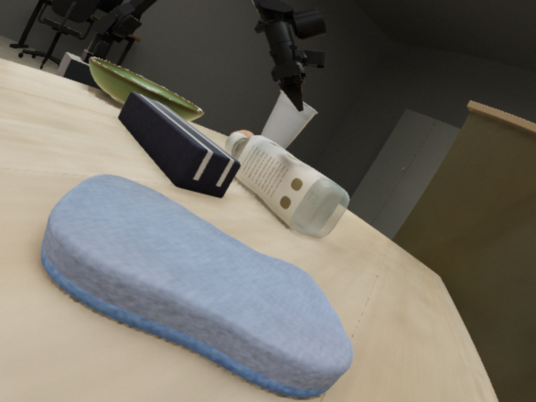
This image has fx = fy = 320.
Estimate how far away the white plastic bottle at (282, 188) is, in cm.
31.4
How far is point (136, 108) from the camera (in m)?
0.283
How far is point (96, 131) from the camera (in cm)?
23.1
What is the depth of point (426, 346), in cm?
20.4
